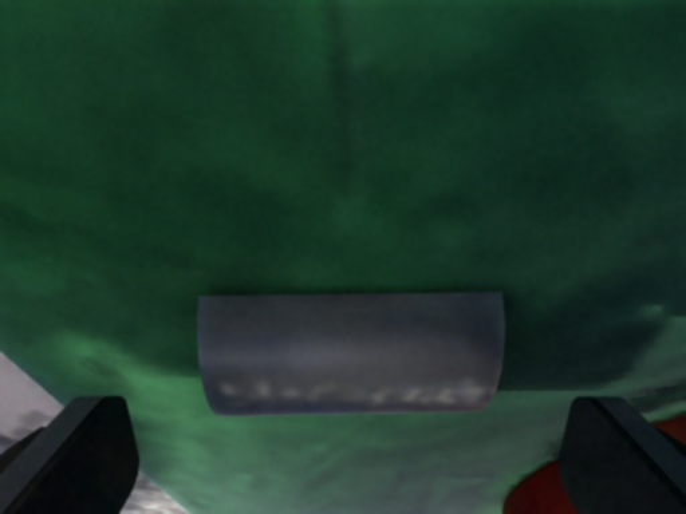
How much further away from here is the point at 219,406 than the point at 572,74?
About 1.3 inches.
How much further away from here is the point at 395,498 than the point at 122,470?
About 4.1 inches.
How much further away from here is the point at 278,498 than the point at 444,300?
About 3.4 inches.
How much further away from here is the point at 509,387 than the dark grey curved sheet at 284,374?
About 1.2 inches.
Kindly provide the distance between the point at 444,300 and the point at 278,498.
approx 5.5 inches
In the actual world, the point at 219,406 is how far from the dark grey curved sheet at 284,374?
Around 0.8 inches, point to point.
